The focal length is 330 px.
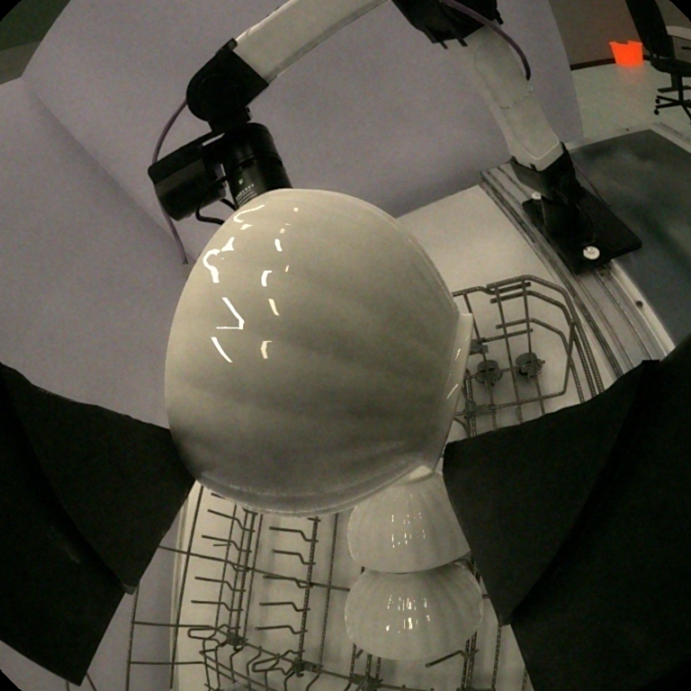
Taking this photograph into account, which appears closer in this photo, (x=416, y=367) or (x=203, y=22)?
(x=416, y=367)

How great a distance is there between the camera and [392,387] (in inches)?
2.81

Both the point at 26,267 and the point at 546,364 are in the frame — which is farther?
the point at 26,267

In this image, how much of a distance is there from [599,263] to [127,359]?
0.83m

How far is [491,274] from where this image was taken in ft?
1.54

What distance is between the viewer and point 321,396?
0.07 meters

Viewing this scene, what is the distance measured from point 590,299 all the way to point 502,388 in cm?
19.1

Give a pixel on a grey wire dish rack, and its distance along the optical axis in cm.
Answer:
[235,638], 27.6 cm

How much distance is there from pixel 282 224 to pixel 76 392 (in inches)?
23.14

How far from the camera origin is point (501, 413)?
0.35m

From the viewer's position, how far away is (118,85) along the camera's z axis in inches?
16.73

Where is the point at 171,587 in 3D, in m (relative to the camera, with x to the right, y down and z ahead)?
(-0.328, 0.455, 0.435)

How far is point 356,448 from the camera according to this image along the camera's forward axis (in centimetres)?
7.1

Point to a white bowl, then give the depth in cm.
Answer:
(287, 357), 6.4 cm

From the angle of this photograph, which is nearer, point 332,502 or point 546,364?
point 332,502

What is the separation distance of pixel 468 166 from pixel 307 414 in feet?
2.54

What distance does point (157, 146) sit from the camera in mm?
299

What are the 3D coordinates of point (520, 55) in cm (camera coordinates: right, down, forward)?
(18.0, -29.9, 20.6)

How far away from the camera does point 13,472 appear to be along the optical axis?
2.8 centimetres
